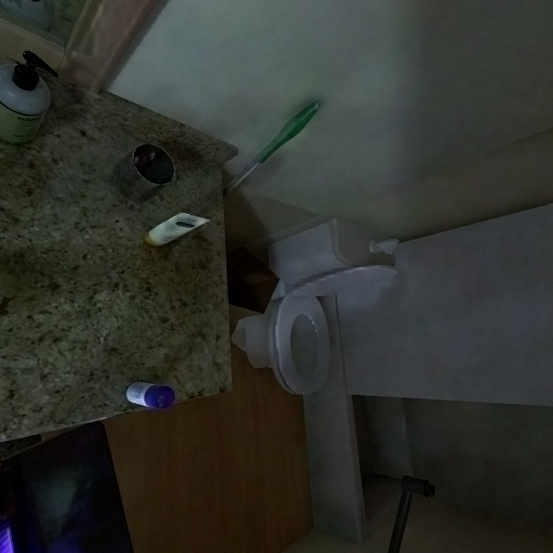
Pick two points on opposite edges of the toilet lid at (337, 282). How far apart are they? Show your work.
Physical span ≈ 49.4 cm
Edges: (292, 294), (396, 268)
Span in the image = sqrt((396 - 292)^2 + (294 - 268)^2) = 107 px
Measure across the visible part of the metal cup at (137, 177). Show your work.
Physical span ≈ 12.0 cm
Edges: (120, 195), (165, 150)
Span in the image = sqrt((165 - 120)^2 + (195 - 150)^2) = 64 px
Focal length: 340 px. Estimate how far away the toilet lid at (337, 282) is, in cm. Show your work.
Distance = focal length * physical span / span in the image = 340 * 49.4 / 107 = 157.0 cm
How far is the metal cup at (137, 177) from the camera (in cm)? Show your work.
Distance = focal length * physical span / span in the image = 340 * 12.0 / 64 = 63.8 cm
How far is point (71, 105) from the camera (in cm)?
60.5
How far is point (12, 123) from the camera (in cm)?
49.9
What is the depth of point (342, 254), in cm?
134.2
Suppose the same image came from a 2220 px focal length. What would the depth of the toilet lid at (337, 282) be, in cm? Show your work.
Distance = focal length * physical span / span in the image = 2220 * 49.4 / 107 = 1024.9 cm
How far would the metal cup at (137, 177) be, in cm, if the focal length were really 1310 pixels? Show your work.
Distance = focal length * physical span / span in the image = 1310 * 12.0 / 64 = 245.6 cm
